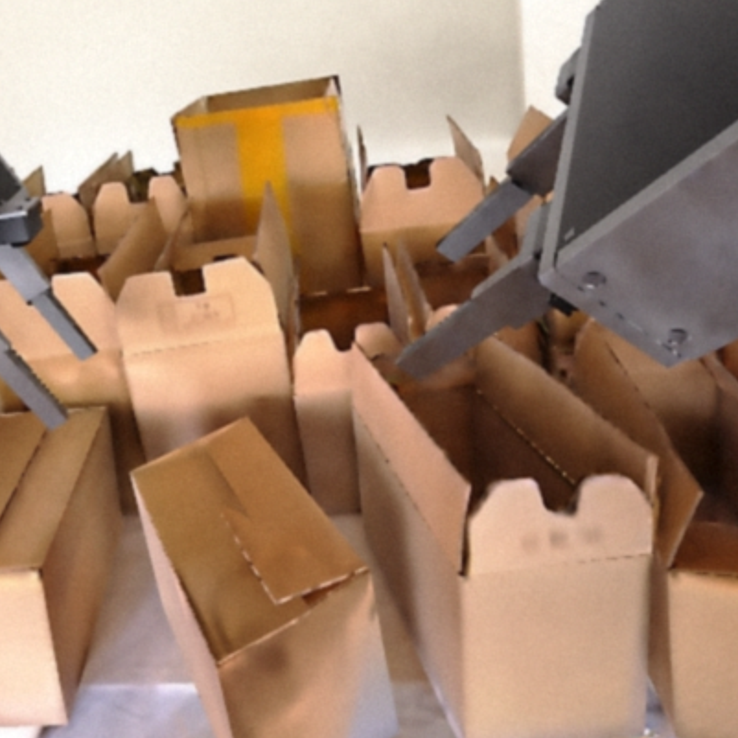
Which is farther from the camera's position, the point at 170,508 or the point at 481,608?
the point at 170,508

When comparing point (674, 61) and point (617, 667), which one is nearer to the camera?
point (674, 61)

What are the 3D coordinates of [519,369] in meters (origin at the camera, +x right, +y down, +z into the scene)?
(0.091, -0.004, 0.467)

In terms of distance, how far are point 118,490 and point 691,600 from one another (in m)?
0.427

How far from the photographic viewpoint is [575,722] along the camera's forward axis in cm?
43.4

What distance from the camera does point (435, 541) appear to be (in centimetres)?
40.0

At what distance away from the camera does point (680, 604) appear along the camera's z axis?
38.8 cm

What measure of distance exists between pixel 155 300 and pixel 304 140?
29.7 centimetres

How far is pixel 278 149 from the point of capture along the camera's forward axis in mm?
715

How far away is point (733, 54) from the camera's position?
0.534 ft

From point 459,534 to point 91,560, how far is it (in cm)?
28.7

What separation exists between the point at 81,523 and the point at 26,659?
8.7 centimetres

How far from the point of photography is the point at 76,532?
0.473 m

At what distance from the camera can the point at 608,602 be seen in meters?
0.397

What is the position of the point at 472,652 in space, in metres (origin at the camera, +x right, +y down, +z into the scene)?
(0.047, 0.139, 0.400)

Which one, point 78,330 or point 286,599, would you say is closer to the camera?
point 286,599

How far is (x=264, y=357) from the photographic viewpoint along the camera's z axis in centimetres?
54.4

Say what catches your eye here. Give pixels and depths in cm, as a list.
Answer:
- brown cardboard box (245, 564): 39.6 cm
